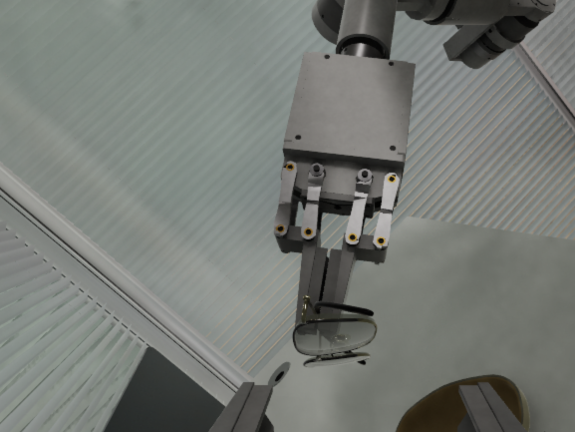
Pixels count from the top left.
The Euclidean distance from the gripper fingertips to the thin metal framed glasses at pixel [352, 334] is 6.3 cm.
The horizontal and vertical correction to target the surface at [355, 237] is 0.4 cm to the left and 4.9 cm up.
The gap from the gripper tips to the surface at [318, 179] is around 17.5 cm.
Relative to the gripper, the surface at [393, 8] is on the right.
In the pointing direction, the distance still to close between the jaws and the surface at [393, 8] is 24.6 cm.
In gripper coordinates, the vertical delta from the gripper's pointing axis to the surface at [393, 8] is 23.2 cm up.
